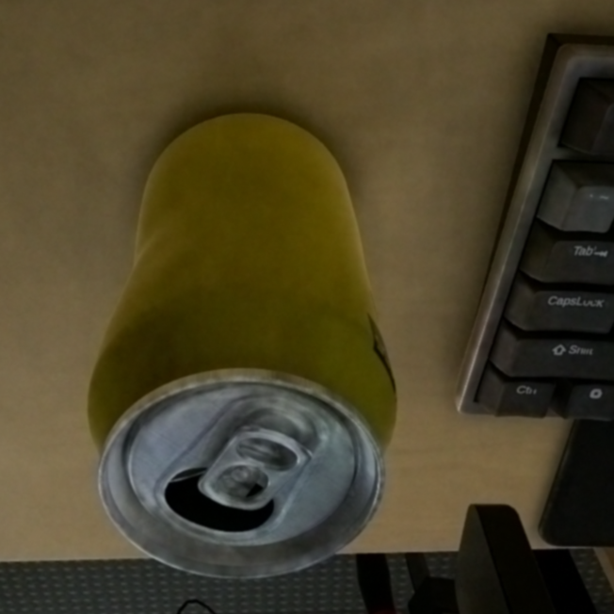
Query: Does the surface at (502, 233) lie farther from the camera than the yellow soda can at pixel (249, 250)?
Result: yep
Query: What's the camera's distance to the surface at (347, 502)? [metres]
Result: About 0.156 metres from the camera.
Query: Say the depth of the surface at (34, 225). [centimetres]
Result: The surface at (34, 225) sits about 24.7 centimetres away.
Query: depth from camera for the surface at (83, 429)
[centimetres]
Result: 30.0 centimetres, roughly.
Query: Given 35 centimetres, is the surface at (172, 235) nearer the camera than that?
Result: yep
